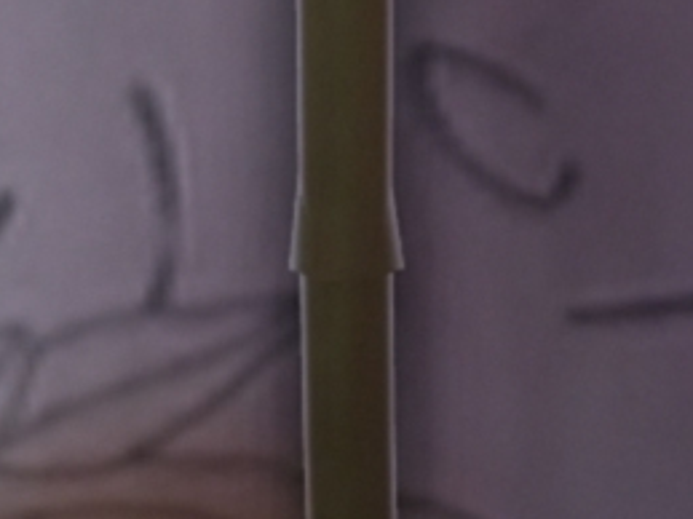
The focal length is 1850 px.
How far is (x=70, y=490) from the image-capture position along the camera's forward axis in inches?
3.96

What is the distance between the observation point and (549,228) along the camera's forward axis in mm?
101

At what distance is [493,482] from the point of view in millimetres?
103

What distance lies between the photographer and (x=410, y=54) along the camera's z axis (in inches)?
3.88

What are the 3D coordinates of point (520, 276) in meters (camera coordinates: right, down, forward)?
(0.009, 0.001, 0.101)

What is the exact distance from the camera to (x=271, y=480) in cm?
10.2

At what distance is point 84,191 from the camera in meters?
0.10

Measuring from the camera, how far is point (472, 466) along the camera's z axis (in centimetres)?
10.2

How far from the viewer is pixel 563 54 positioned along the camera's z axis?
9.9 cm

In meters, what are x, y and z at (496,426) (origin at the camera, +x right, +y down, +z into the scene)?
(0.008, 0.009, 0.102)

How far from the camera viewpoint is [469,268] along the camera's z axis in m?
0.10

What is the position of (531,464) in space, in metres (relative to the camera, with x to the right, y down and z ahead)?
(0.010, 0.011, 0.103)
